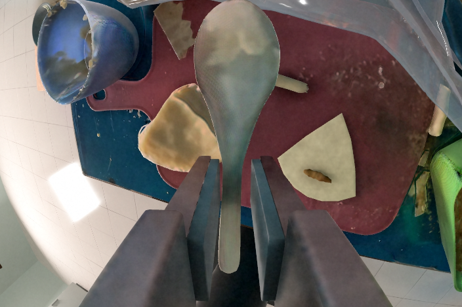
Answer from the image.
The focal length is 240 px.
The forward distance from the fingertips along the approach axis to the blue cup at x=67, y=16 is 0.118 meters.
Depth-wise, along the approach, the jagged tan scrap at x=169, y=11 lies in front of the fingers by 0.129 meters.
To grasp the green rectangular container at x=455, y=173, the jaws have to slide right.
The camera is separated from the green rectangular container at x=455, y=173 by 0.110 meters.
I need to move sideways to line up with the blue cup at x=67, y=16, and the move is 0.159 meters to the left.
From the hand camera's perspective, the jagged tan scrap at x=169, y=11 is offset from the gripper centerline by 0.105 meters up.
